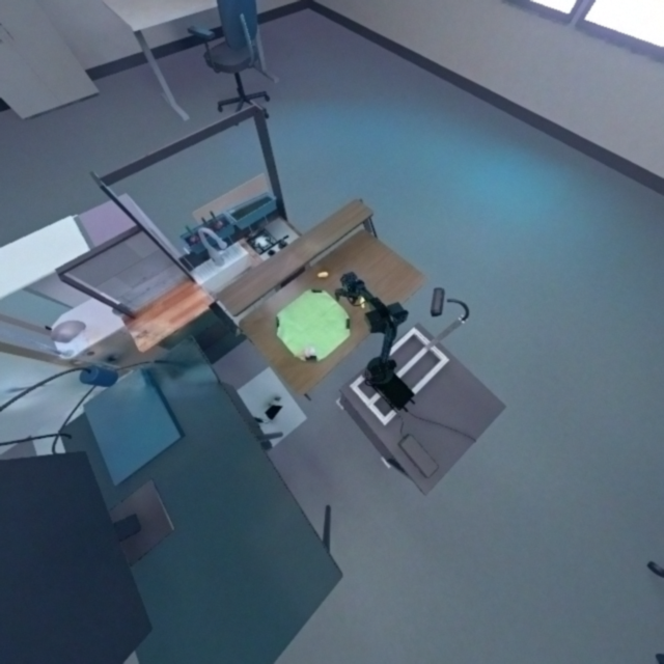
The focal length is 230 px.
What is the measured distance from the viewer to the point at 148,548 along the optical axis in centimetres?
78.5

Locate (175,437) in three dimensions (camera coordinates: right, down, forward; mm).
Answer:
(-600, 404, 894)

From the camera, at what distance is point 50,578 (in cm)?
52.6

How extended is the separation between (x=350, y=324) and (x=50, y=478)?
3.391 ft

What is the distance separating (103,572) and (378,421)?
0.88 metres

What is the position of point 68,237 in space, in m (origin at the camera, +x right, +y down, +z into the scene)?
(-1.153, -0.416, 1.021)

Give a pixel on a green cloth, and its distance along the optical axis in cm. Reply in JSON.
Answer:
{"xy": [322, 330], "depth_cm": 99.3}

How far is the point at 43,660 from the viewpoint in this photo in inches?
17.62

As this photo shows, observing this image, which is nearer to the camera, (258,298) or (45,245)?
(258,298)

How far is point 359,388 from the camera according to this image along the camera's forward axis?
944mm

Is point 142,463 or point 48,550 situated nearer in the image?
point 48,550

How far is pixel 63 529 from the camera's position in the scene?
1.974 ft

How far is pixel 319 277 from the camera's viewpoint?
1.09 meters

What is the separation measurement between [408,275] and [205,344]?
4.085 feet

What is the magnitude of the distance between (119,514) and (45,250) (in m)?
1.11

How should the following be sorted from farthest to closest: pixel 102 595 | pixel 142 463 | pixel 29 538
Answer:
pixel 142 463, pixel 102 595, pixel 29 538

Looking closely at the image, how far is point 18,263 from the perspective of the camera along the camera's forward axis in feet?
3.18

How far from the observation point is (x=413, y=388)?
923mm
